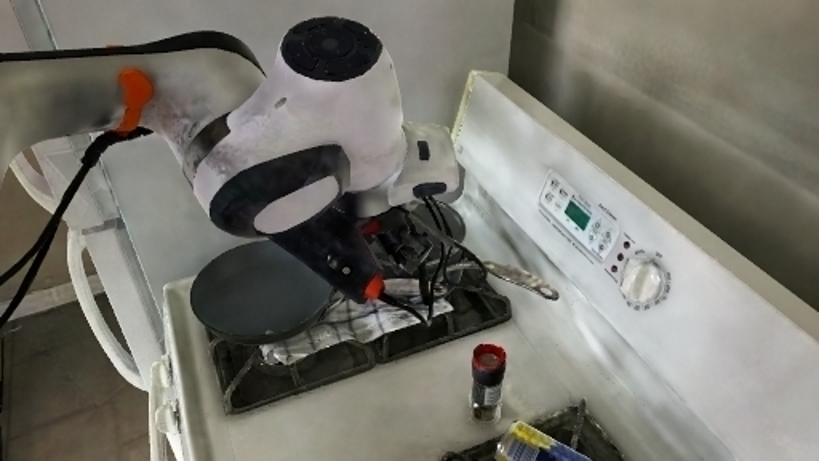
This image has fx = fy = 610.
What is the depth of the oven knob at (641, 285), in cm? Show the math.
True span ≈ 5.2 cm
Edges: (640, 302), (645, 256)
Apparent span = √((645 − 640)² + (302 − 256)²) = 46 px
Depth = focal length × true span / apparent span = 610 × 5.2 / 46 = 69.0 cm
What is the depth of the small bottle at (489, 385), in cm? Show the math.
True span ≈ 3.7 cm
Edges: (471, 384), (502, 387)
Apparent span = √((502 − 471)² + (387 − 384)²) = 31 px
Depth = focal length × true span / apparent span = 610 × 3.7 / 31 = 72.8 cm
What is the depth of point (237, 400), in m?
0.852
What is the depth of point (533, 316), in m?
0.942
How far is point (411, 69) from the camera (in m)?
0.995
